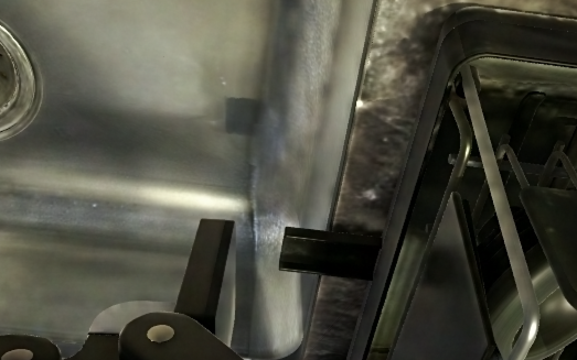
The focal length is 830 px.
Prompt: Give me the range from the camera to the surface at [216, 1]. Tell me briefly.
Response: The camera is 0.536 m from the surface at [216, 1].

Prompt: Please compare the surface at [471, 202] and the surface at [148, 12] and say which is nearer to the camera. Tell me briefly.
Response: The surface at [471, 202], I think.

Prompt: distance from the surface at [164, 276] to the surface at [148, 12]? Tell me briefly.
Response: About 0.193 m, straight-line.

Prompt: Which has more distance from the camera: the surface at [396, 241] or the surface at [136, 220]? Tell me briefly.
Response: The surface at [136, 220].

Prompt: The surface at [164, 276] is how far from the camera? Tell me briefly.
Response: Estimated at 0.612 m.

